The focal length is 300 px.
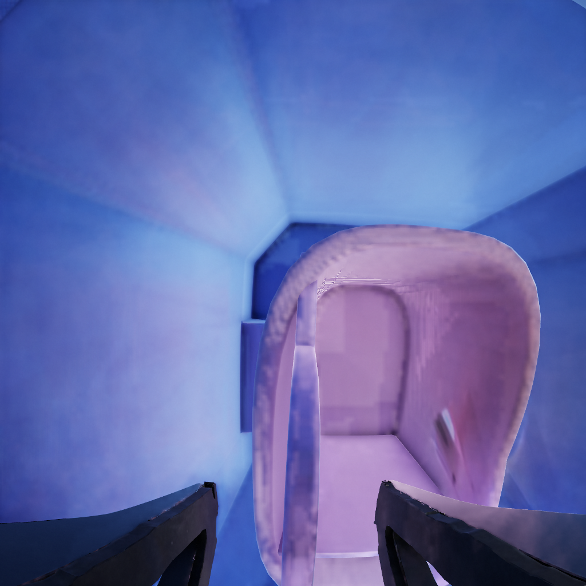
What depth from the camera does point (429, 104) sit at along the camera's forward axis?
3.41 inches

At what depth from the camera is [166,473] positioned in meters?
0.110

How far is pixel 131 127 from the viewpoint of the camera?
0.202ft

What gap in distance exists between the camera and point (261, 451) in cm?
11.0

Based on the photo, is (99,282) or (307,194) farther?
(307,194)

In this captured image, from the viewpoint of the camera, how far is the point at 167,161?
3.28 inches

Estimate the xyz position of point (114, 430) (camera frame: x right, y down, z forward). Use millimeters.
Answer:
(-57, 44, 78)

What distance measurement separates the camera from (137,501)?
0.085m

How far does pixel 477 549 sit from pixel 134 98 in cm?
10.4

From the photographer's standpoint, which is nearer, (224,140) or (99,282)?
(99,282)

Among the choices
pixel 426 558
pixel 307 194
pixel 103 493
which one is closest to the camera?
pixel 426 558

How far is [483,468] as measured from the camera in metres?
0.125

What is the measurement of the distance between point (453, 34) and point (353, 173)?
102 mm

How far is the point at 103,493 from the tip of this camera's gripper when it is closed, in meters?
0.061

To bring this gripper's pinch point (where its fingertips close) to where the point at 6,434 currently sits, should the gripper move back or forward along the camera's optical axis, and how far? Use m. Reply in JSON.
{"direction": "back", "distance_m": 0.029}

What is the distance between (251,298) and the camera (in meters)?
0.263

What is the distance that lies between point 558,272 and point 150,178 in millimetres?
255

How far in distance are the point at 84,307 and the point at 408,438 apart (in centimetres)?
25.5

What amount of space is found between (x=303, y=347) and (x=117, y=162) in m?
0.080

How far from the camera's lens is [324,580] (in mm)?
124

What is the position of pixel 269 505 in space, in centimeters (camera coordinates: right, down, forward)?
(-1.0, 9.4, 11.1)

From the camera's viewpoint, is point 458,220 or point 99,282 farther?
point 458,220

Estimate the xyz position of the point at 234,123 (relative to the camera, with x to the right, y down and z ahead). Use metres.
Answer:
(-0.020, -0.059, 0.094)

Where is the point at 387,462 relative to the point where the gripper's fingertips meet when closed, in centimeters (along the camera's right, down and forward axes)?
(7.5, 7.8, 14.1)

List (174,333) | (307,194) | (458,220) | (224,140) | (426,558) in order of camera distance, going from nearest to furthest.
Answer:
(426,558) → (224,140) → (174,333) → (307,194) → (458,220)

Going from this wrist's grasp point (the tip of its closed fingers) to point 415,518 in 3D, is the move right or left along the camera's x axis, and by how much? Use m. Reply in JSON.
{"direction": "right", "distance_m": 0.022}

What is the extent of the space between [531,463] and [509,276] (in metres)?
0.182
